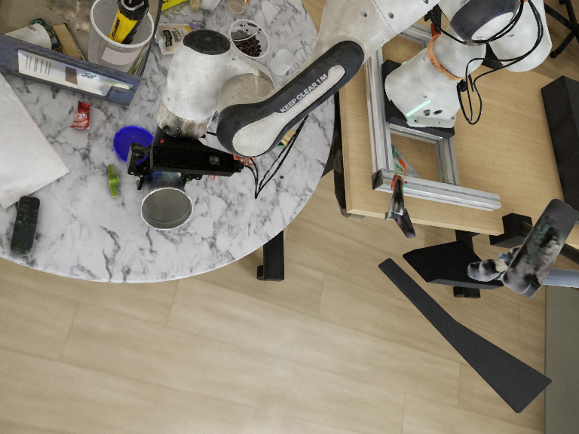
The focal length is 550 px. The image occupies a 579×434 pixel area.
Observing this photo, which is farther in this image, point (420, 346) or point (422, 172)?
point (420, 346)

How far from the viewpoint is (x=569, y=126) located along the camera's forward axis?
1.692 m

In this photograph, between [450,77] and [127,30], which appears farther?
[450,77]

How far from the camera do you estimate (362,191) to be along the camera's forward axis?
131.4 cm

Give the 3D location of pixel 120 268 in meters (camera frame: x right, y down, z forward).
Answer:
(-0.318, 0.097, 1.043)

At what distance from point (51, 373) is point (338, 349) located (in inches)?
38.72

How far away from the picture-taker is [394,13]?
0.785 metres

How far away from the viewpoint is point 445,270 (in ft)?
4.842

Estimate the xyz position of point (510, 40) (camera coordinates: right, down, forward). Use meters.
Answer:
(0.429, -0.344, 1.057)

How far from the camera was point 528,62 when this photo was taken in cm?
108.3

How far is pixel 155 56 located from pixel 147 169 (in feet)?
1.116

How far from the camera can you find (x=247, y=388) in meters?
1.853

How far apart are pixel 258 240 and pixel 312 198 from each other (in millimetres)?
1053

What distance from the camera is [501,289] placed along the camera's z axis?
256.6cm

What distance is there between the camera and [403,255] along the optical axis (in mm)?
1481

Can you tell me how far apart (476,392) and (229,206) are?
5.346 feet

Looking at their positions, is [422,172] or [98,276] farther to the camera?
[422,172]

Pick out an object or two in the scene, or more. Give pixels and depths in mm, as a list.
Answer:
- silver cup (155, 208): 1077 mm
- black remote (20, 230): 968 mm
